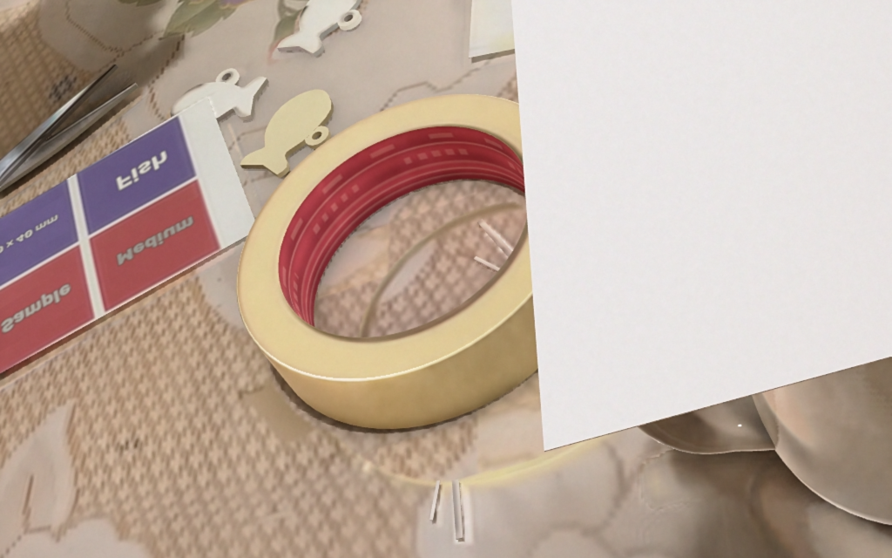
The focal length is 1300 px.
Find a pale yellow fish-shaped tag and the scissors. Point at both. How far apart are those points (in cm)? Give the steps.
Pale yellow fish-shaped tag: at (312, 105), depth: about 47.5 cm
Scissors: at (14, 163), depth: about 51.7 cm
Offset in the image plane: about 12.4 cm
Depth offset = 51.7 - 47.5 = 4.2 cm
Distance = sqrt(offset in the image plane^2 + depth offset^2) = sqrt(12.4^2 + 4.2^2) = 13.1 cm
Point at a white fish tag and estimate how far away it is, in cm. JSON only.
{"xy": [219, 91], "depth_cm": 50.2}
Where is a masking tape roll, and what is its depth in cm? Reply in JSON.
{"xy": [322, 199], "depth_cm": 41.4}
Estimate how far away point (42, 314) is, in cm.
45.8
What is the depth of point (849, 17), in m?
0.161
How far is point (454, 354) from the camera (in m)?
0.346
